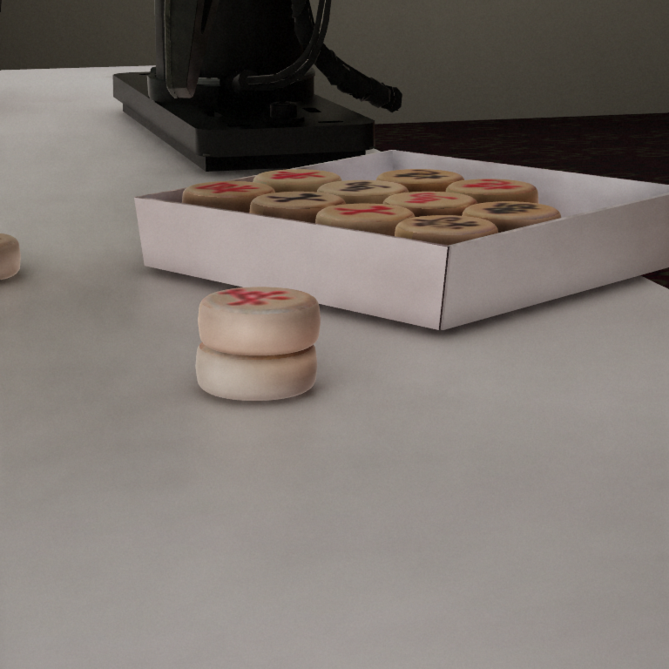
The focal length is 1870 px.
I'd like the distance from the camera to the spot at pixel (249, 158). Measure in inches. No need to be exact. Use a full sentence. The distance from the camera to the spot at pixel (249, 158) is 28 inches.
When you look at this photo, can you tell me which of the two, the spot at pixel (387, 273) or the spot at pixel (621, 194), is positioned farther away from the camera that took it? Use a full sentence. Of the spot at pixel (387, 273) and the spot at pixel (621, 194), the one with the larger depth is the spot at pixel (621, 194).
is the spot at pixel (268, 298) further away than 7 inches from cam
Return a boolean. true
